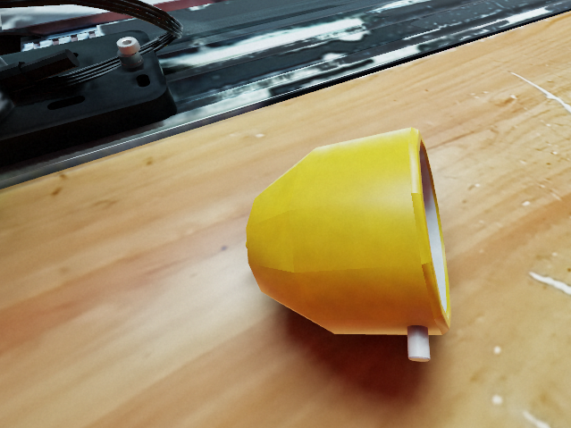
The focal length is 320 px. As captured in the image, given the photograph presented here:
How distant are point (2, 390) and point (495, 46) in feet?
0.98

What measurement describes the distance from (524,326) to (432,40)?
0.20m

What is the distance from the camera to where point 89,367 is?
0.388 feet

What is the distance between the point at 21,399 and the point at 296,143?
13.1cm

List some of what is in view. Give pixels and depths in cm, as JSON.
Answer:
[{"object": "yellow acorn-shaped container", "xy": [333, 231], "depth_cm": 7.3}]

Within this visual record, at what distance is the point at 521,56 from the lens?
18.4 centimetres

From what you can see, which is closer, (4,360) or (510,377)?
(510,377)

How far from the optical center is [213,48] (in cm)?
21.4

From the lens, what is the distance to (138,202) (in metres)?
0.15

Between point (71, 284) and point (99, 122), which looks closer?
point (71, 284)

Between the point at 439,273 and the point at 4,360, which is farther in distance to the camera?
the point at 4,360

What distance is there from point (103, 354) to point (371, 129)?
14.4cm

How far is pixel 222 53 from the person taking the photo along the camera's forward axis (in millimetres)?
210

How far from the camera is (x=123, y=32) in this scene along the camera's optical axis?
204mm

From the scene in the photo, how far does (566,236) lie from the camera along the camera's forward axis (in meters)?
0.12

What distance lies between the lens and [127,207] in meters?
0.15

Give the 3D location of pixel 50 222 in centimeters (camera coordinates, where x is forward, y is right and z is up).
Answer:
(14.9, -9.3, -0.1)

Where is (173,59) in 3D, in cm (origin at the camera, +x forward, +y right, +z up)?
(21.0, -6.8, 10.1)
